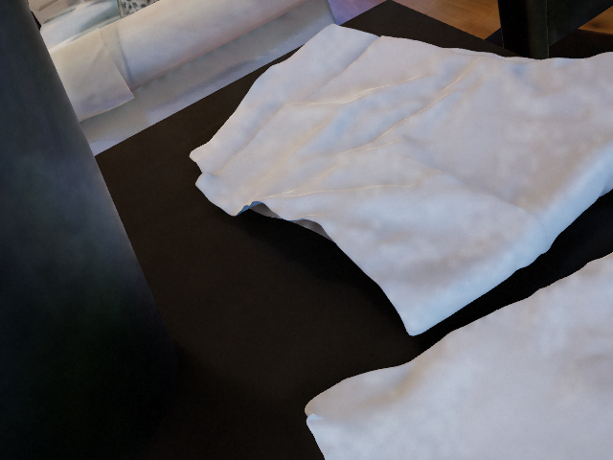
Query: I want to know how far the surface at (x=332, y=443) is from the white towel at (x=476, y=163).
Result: Approximately 23.1cm.
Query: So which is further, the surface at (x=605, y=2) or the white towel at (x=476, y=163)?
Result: The surface at (x=605, y=2).
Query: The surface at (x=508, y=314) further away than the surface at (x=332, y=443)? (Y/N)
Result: Y.
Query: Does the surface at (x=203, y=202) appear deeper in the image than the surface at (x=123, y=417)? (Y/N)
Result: Y.
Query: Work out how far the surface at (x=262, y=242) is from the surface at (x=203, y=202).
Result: Approximately 11.0cm.
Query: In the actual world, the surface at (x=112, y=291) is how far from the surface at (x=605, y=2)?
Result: Approximately 63.1cm.
